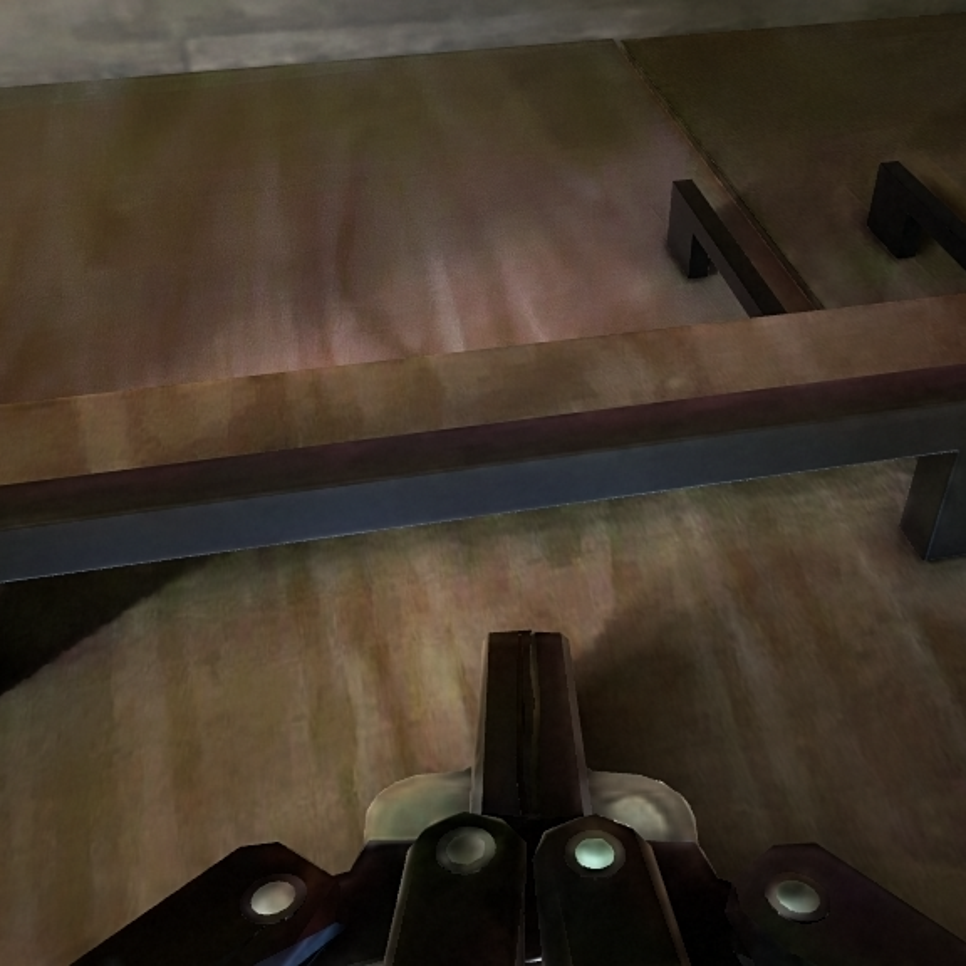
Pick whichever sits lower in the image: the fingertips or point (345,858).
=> Point (345,858).
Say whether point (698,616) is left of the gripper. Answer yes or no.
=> No.
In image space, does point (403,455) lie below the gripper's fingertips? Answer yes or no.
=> No.
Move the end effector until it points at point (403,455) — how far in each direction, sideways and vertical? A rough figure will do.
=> 2 cm to the left; 3 cm up.
